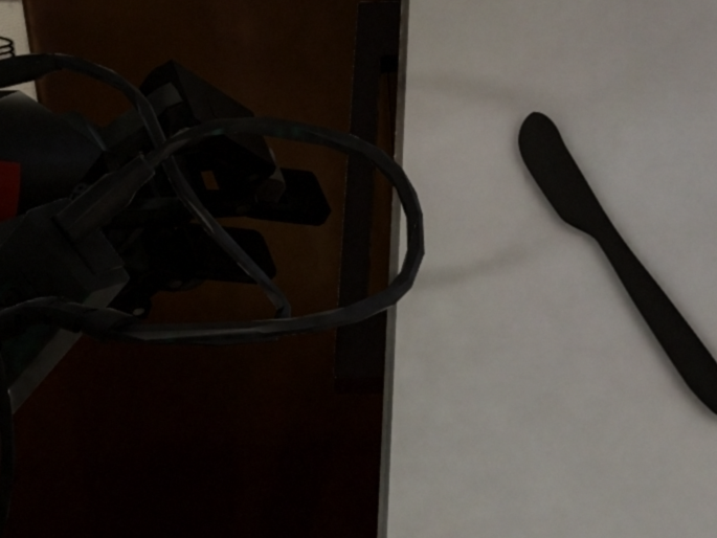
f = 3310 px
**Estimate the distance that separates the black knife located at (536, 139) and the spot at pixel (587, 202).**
~4 centimeters.

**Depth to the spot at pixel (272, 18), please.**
~157 centimeters.

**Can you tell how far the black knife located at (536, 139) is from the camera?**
~114 centimeters.

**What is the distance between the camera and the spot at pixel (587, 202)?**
~111 centimeters.

